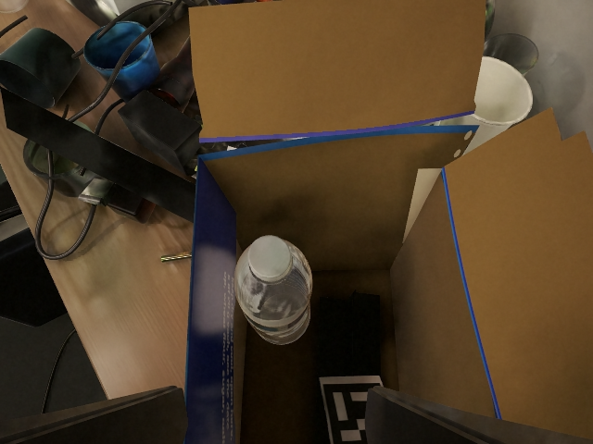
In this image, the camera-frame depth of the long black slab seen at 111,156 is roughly 44.9 cm.
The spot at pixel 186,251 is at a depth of 47.8 cm.
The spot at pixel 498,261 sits 20.5 cm from the camera.
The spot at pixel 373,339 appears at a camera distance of 42.7 cm.
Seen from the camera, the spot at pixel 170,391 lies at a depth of 8.0 cm.
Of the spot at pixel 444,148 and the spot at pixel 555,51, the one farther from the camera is the spot at pixel 555,51.
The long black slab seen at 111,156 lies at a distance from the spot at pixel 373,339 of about 34.3 cm.
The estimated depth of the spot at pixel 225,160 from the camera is 27.1 cm.
